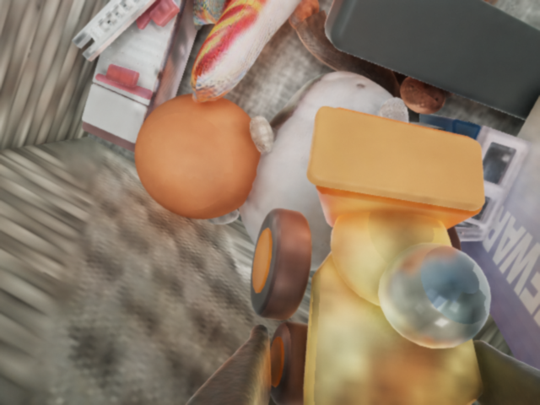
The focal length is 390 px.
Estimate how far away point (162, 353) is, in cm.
16.4
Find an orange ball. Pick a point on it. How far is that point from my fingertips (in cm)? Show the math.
Where the fingertips would meet: at (369, 363), depth ~ 13.9 cm
Orange ball: at (218, 167), depth ~ 22.4 cm
Ahead = object depth - fingertip depth = 22.4 - 13.9 = 8.5 cm
Right of the fingertips ~ -6.4 cm
Down from the fingertips ~ -7.7 cm
Straight-line distance = sqrt(ahead**2 + right**2 + down**2) = sqrt(8.5**2 + (-6.4)**2 + (-7.7)**2) = 13.1 cm
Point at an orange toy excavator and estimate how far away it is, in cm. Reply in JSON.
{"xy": [399, 240], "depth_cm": 11.5}
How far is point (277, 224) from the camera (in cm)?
13.5
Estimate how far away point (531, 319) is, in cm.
17.6
